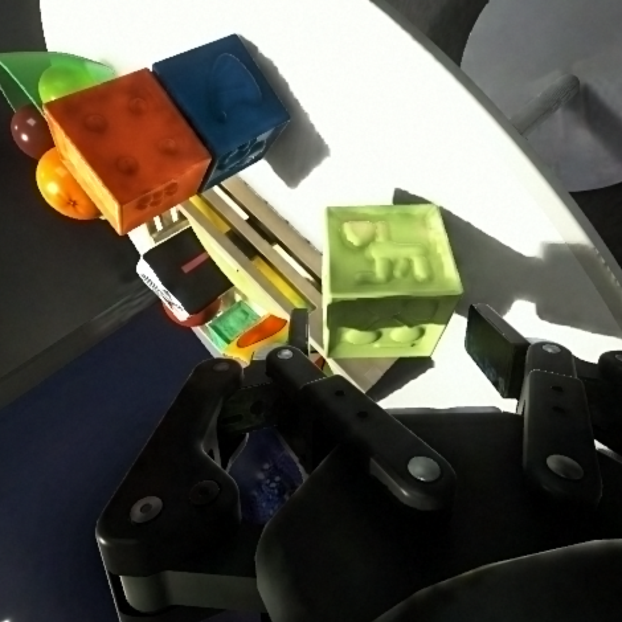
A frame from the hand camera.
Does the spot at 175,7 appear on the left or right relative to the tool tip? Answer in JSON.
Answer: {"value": "left"}
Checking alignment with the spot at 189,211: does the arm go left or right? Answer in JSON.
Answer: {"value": "left"}
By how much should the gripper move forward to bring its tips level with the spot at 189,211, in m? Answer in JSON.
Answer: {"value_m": 0.135}
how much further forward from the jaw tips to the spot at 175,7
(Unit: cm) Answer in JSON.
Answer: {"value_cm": 13.2}
